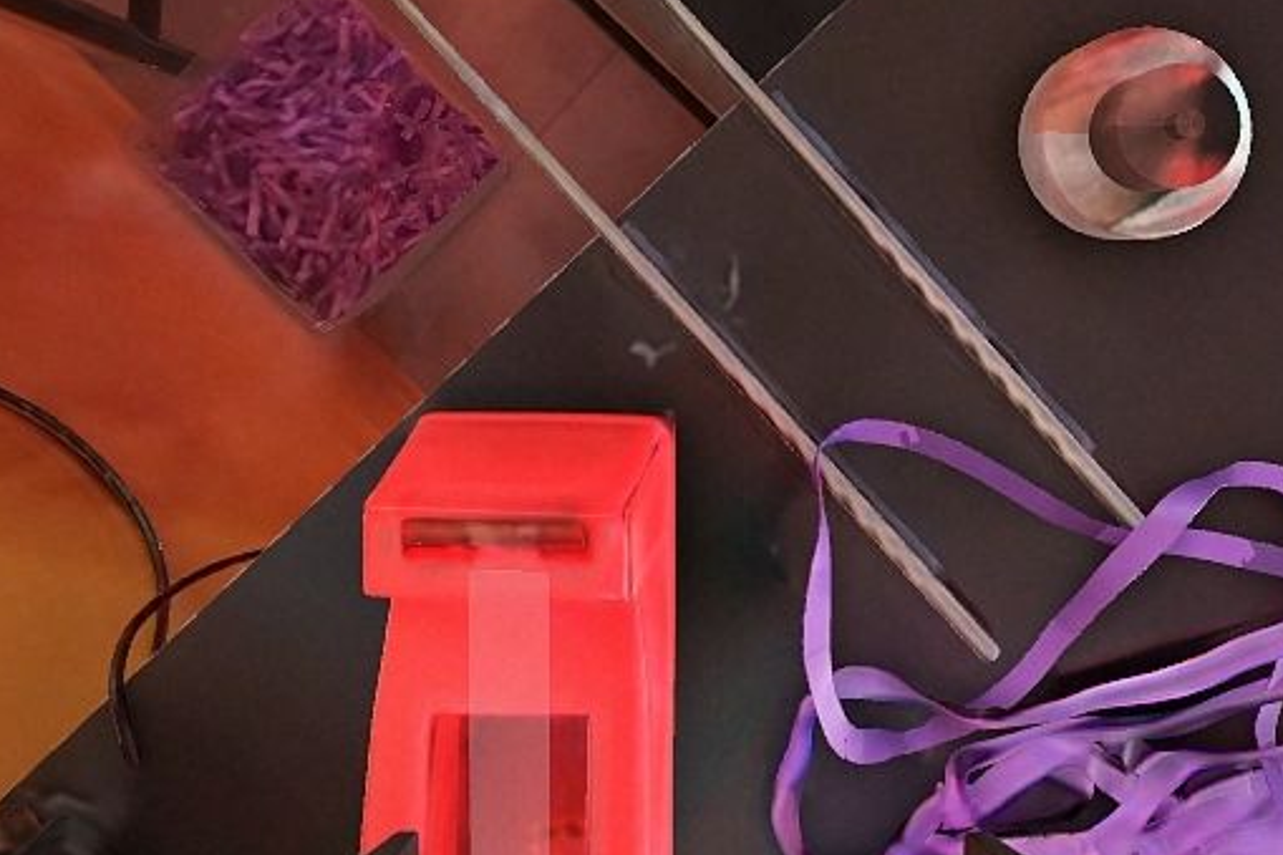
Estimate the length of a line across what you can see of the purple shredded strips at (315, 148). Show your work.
Actual size ≈ 27.6 cm
Edge pixels: (229, 235), (409, 55)
Size in pixels = √((409 - 229)² + (235 - 55)²) = 255 px
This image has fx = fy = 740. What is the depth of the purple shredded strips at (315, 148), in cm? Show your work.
Depth = focal length · actual size / size in pixels = 740 · 27.6 / 255 = 80.1 cm
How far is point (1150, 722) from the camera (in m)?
0.190
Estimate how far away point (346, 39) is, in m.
0.775
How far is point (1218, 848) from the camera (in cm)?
18.7
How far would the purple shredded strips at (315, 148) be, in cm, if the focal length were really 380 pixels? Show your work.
Depth = focal length · actual size / size in pixels = 380 · 27.6 / 255 = 41.1 cm
